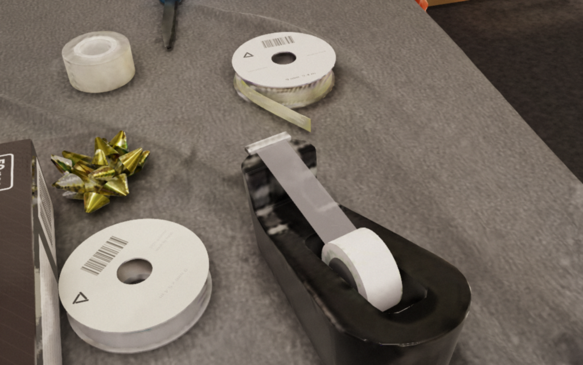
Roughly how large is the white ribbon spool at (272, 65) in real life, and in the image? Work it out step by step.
True size ≈ 8.4 cm
Edges: (237, 48), (329, 92)
Apparent size = √((329 - 237)² + (92 - 48)²) = 102 px
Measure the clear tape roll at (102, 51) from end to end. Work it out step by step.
True size ≈ 5.3 cm
Edges: (66, 69), (131, 53)
Apparent size = √((131 - 66)² + (69 - 53)²) = 67 px
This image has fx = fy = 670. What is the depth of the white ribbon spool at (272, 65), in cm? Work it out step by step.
Distance from the camera = focal length · true size / apparent size = 670 · 8.4 / 102 = 55.2 cm
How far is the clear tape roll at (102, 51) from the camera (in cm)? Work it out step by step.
Distance from the camera = focal length · true size / apparent size = 670 · 5.3 / 67 = 53.0 cm
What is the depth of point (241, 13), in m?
0.620
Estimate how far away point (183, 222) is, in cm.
42.3
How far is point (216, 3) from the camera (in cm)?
64.7
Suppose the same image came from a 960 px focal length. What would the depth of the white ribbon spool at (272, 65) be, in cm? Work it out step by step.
Distance from the camera = focal length · true size / apparent size = 960 · 8.4 / 102 = 79.1 cm
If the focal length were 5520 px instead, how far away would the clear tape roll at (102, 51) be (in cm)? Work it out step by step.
Distance from the camera = focal length · true size / apparent size = 5520 · 5.3 / 67 = 436.7 cm
